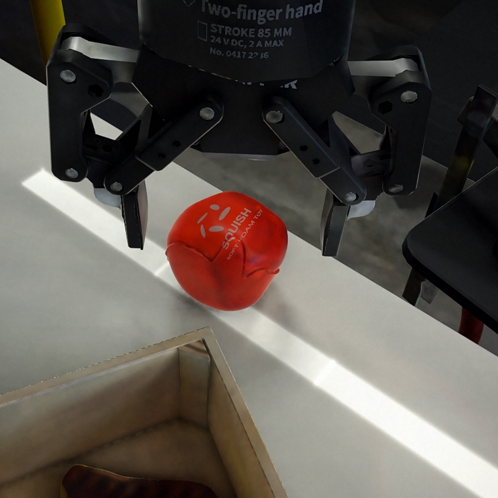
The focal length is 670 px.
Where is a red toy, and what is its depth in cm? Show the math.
Location: (224, 250)
Opposite edges: (191, 297), (258, 201)
Apparent size = √((258 − 191)² + (297 − 201)²) = 117 px
Real size ≈ 5.8 cm
Distance = focal length × real size / apparent size = 670 × 5.8 / 117 = 33.2 cm
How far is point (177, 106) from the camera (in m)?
0.26
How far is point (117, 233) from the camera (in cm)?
38.0
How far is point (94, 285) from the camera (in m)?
0.35
